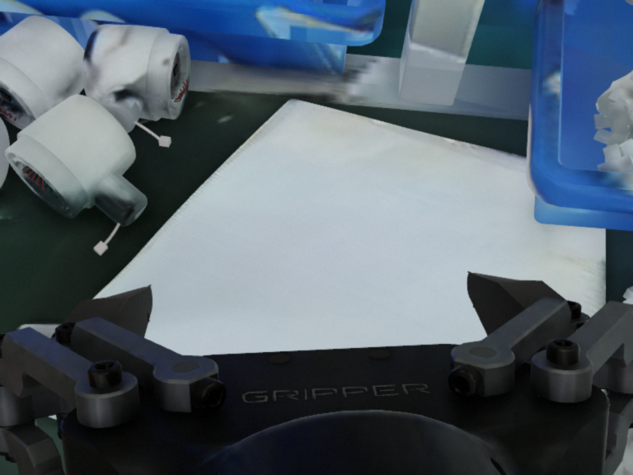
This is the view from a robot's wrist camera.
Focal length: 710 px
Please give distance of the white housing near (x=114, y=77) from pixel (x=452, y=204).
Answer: 0.226 metres
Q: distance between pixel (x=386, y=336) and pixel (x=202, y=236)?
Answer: 0.127 metres
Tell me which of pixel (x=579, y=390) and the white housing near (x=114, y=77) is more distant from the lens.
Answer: The white housing near (x=114, y=77)
